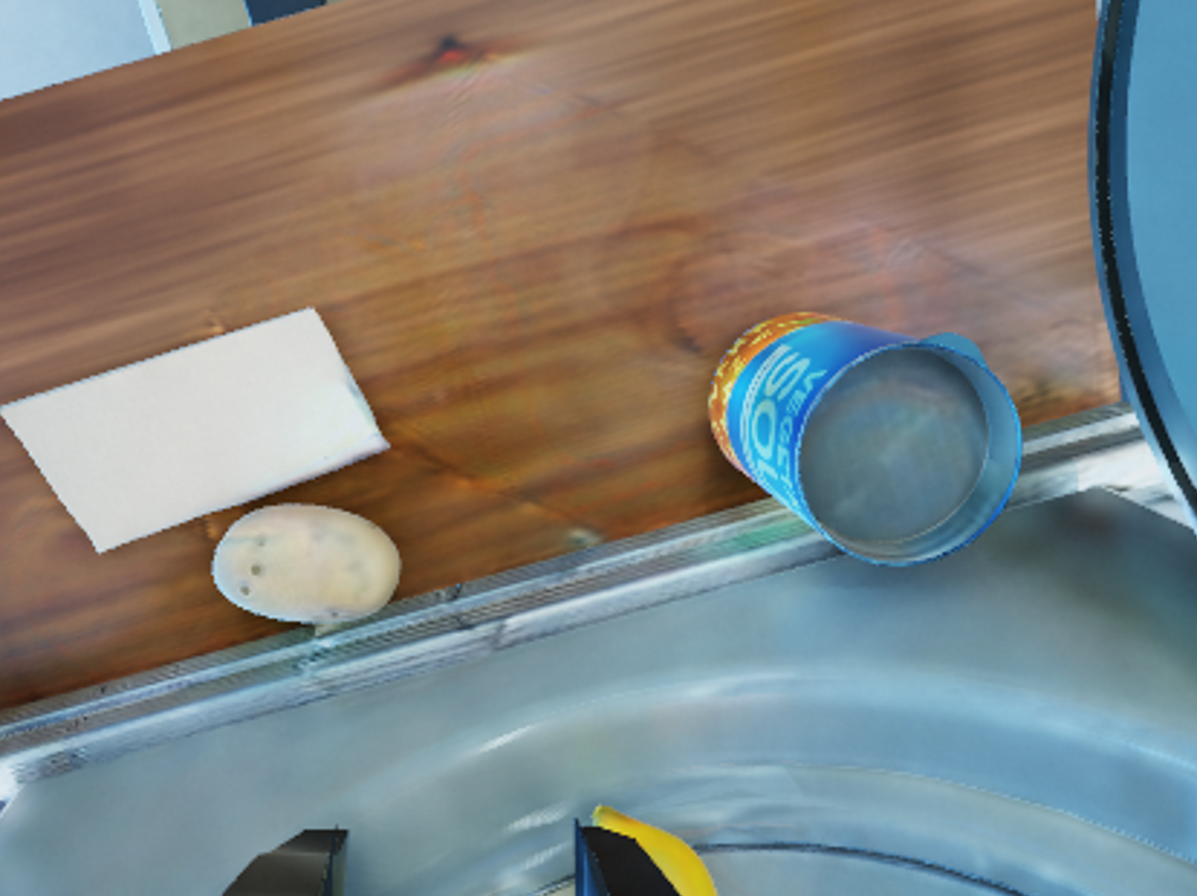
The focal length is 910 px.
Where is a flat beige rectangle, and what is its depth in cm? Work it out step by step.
Pixel: (293, 411)
Opposite edges: (49, 479), (352, 376)
Size in the image = sqrt((352 - 49)**2 + (479 - 376)**2) = 320 px
Real size ~ 11.2 cm
Depth = focal length * real size / size in the image = 910 * 11.2 / 320 = 31.9 cm
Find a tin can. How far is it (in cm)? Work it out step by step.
Pixel: (767, 385)
Opposite edges: (761, 484), (834, 317)
Size in the image = sqrt((834 - 761)**2 + (484 - 317)**2) = 182 px
Real size ~ 5.8 cm
Depth = focal length * real size / size in the image = 910 * 5.8 / 182 = 29.0 cm
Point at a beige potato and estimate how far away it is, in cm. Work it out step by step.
Pixel: (319, 550)
Opposite edges: (213, 563), (398, 563)
Size in the image = 398 - 213 = 185 px
Real size ~ 6.2 cm
Depth = focal length * real size / size in the image = 910 * 6.2 / 185 = 30.5 cm
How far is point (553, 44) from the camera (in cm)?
29.0
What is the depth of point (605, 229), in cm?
30.7
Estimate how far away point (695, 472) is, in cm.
33.3
